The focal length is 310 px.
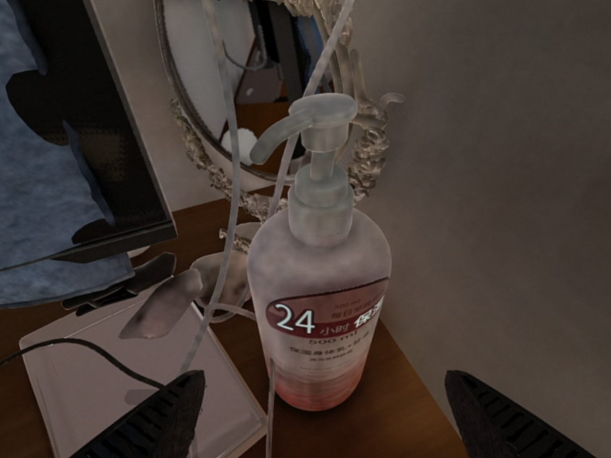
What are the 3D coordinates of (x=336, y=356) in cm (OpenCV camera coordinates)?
(1.5, 5.8, 14.8)

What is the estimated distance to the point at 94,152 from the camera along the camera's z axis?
0.147 m

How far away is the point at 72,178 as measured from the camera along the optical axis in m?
0.147

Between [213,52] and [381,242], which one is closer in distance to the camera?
[381,242]

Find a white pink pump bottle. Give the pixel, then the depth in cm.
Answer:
(340,292), 10.9 cm

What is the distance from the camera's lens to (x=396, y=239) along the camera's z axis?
20.8 cm

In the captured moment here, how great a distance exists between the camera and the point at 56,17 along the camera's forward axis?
11.2 centimetres

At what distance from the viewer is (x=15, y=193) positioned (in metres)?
0.142

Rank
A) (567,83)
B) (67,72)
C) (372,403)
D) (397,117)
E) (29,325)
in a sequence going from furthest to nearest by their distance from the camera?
1. (29,325)
2. (372,403)
3. (397,117)
4. (67,72)
5. (567,83)

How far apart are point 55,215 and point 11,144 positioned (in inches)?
1.52

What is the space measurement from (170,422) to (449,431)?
0.184 meters

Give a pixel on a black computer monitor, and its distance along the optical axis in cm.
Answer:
[58, 16], 11.2 cm

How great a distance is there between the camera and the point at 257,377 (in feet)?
0.732

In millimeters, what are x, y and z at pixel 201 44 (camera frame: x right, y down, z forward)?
(-60, -108, 176)

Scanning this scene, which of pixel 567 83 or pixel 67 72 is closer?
pixel 567 83

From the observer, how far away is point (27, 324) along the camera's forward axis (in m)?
0.251

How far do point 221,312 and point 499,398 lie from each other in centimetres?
20.6

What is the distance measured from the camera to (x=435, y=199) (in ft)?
0.532

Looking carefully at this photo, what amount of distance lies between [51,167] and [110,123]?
0.107ft

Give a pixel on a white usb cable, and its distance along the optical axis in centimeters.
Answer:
(325, 55), 11.1 centimeters
